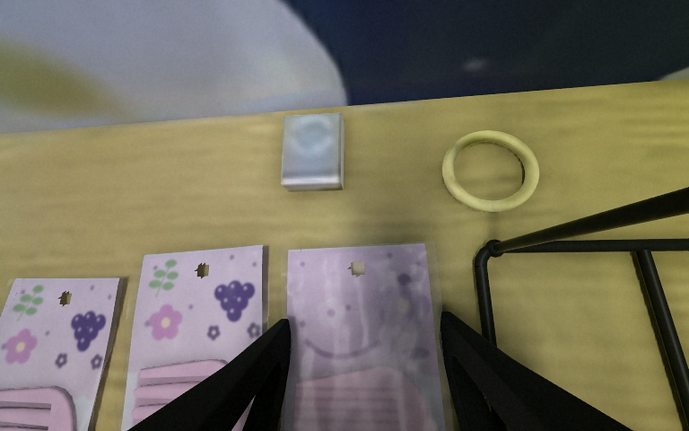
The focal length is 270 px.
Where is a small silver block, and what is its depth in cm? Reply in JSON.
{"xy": [317, 170], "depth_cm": 12.2}
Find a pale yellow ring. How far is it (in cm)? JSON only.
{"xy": [471, 138], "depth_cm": 12.3}
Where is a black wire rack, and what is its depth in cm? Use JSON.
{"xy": [665, 210], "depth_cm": 4.3}
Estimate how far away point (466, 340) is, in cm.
7.7
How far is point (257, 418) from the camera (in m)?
0.085
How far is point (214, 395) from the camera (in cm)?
6.1
